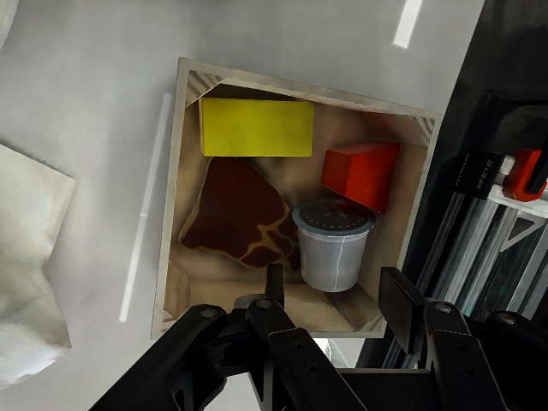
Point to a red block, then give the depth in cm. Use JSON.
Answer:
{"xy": [372, 161], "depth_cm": 19.4}

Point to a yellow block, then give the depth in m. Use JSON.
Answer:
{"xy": [222, 121], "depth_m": 0.177}

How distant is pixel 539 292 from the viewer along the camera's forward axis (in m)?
0.32

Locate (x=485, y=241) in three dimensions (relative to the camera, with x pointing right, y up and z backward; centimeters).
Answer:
(18.4, -3.2, -29.7)

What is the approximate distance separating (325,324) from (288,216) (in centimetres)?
7.0

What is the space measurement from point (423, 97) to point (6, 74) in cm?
25.1

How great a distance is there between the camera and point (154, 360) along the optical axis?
0.09 m

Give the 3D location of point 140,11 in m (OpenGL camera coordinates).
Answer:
(-0.072, 0.105, -0.184)

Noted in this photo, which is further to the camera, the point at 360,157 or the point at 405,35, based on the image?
the point at 405,35

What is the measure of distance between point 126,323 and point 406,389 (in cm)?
19.7

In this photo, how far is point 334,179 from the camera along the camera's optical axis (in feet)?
0.68

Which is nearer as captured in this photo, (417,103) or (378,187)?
(378,187)

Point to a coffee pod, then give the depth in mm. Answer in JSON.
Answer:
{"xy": [330, 226], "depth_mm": 194}

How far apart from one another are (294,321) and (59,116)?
0.17 meters

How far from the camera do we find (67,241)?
20.5 centimetres

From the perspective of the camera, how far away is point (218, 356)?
110mm

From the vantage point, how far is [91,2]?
0.583 ft

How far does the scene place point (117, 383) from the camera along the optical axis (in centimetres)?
8.0

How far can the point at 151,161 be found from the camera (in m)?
0.20

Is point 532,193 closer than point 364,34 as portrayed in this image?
No
